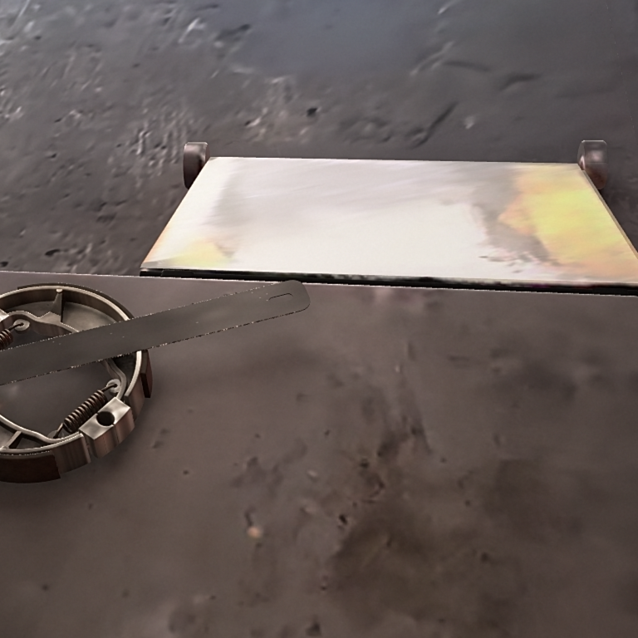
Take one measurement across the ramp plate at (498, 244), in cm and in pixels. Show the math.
Physical span ≈ 29.4 cm
Edge pixels: (181, 201), (613, 215)
Apparent span = √((613 - 181)² + (215 - 201)²) = 432 px
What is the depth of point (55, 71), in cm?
113.6
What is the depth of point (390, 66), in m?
1.105
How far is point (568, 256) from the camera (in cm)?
70.9
